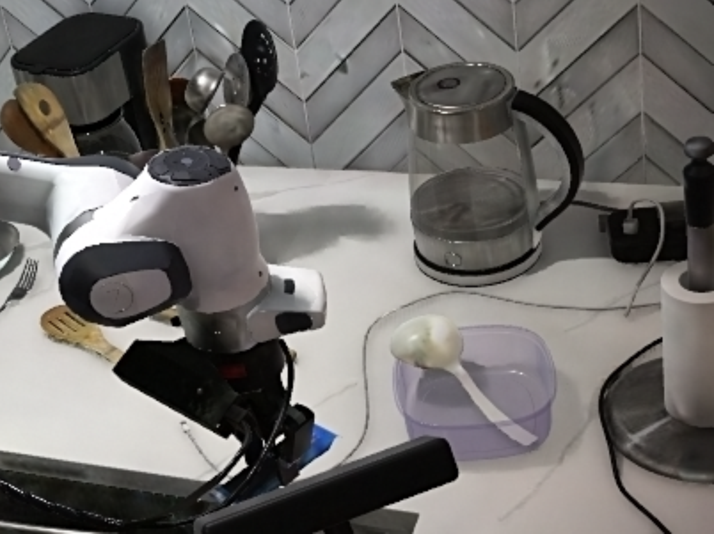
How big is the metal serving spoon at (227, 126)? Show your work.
Actual size: about 6.2 cm
Endpoints: (211, 143), (246, 108)
Size in pixels = sqrt((246 - 211)^2 + (143 - 108)^2) = 49 px
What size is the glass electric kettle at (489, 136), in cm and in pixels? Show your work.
Actual size: about 24.2 cm
Endpoints: (478, 62), (508, 262)
Size in pixels = sqrt((508 - 478)^2 + (262 - 62)^2) = 202 px
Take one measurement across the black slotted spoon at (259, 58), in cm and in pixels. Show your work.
Actual size: about 9.6 cm
Endpoints: (255, 19), (263, 97)
Size in pixels = sqrt((263 - 255)^2 + (97 - 19)^2) = 78 px
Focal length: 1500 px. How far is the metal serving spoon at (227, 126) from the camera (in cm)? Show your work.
Distance from the camera = focal length * actual size / size in pixels = 1500 * 6.2 / 49 = 189.8 cm
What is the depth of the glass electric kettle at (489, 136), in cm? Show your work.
Distance from the camera = focal length * actual size / size in pixels = 1500 * 24.2 / 202 = 179.7 cm
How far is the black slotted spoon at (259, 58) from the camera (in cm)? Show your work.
Distance from the camera = focal length * actual size / size in pixels = 1500 * 9.6 / 78 = 184.6 cm
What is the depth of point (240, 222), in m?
1.257
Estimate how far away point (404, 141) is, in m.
2.038
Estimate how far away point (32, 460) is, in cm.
171.8
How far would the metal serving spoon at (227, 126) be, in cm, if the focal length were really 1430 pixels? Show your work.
Distance from the camera = focal length * actual size / size in pixels = 1430 * 6.2 / 49 = 180.9 cm
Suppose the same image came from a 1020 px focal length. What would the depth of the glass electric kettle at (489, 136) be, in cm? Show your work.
Distance from the camera = focal length * actual size / size in pixels = 1020 * 24.2 / 202 = 122.2 cm
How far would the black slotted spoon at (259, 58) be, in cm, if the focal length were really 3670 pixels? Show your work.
Distance from the camera = focal length * actual size / size in pixels = 3670 * 9.6 / 78 = 451.7 cm
